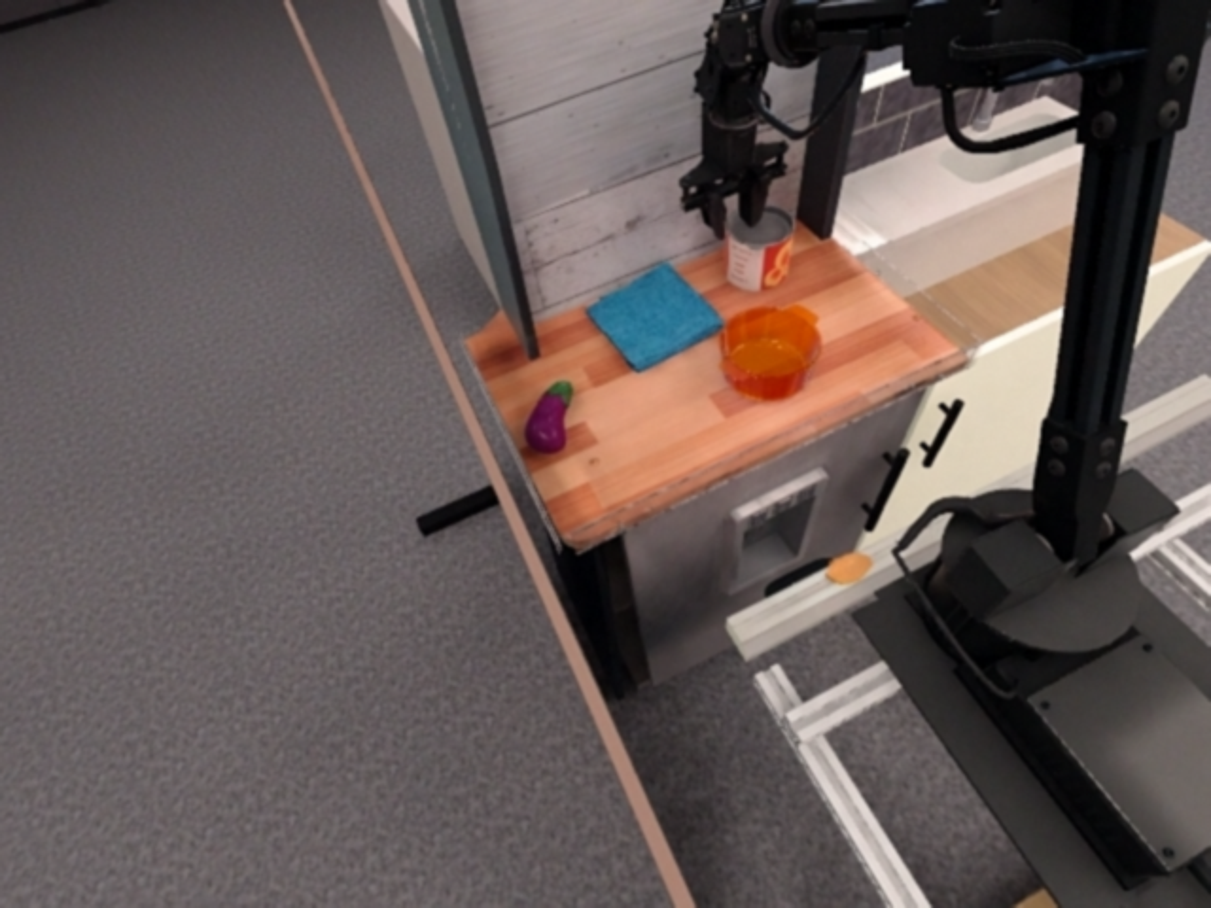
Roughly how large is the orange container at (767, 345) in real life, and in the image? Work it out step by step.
Real span ≈ 8.9 cm
Opposite edges: (721, 352), (820, 352)
Span in pixels = 820 - 721 = 99 px
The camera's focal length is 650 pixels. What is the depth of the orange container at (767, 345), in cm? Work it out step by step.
Distance = focal length × real span / span in pixels = 650 × 8.9 / 99 = 58.4 cm
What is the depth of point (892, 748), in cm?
95.2
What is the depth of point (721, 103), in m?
0.506
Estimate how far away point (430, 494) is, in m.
1.295
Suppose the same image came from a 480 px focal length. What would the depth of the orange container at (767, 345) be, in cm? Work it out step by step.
Distance = focal length × real span / span in pixels = 480 × 8.9 / 99 = 43.2 cm
